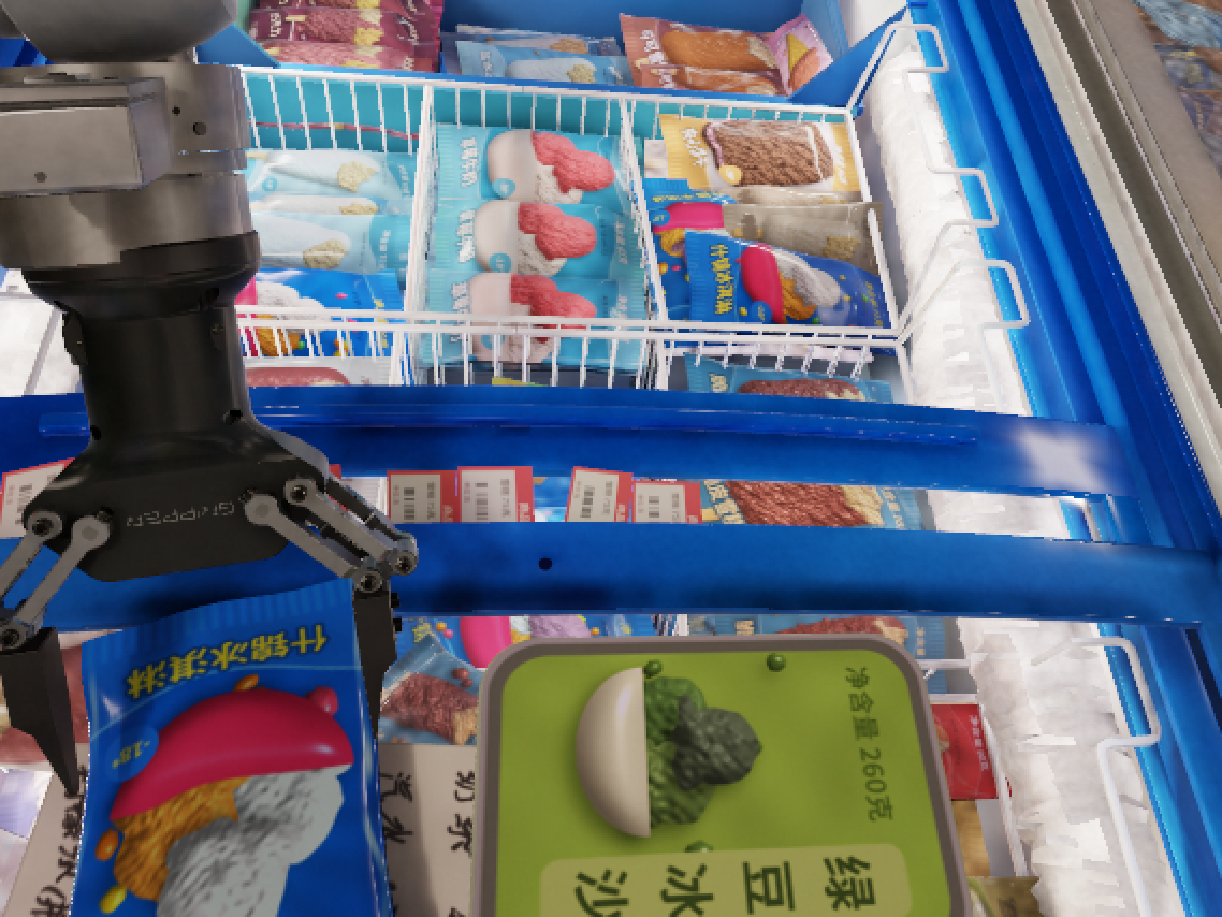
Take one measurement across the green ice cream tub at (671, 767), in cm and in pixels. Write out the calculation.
Real span ≈ 18.3 cm
Opposite edges: (472, 825), (953, 810)
Span in the image = √((953 − 472)² + (825 − 810)²) = 481 px
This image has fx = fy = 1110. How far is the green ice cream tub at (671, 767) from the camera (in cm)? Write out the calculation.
Distance = focal length × real span / span in the image = 1110 × 18.3 / 481 = 42.2 cm
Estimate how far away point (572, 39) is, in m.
1.202
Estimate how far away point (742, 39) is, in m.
1.206
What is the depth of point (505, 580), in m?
0.504
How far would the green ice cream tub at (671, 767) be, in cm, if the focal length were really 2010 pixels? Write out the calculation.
Distance = focal length × real span / span in the image = 2010 × 18.3 / 481 = 76.5 cm
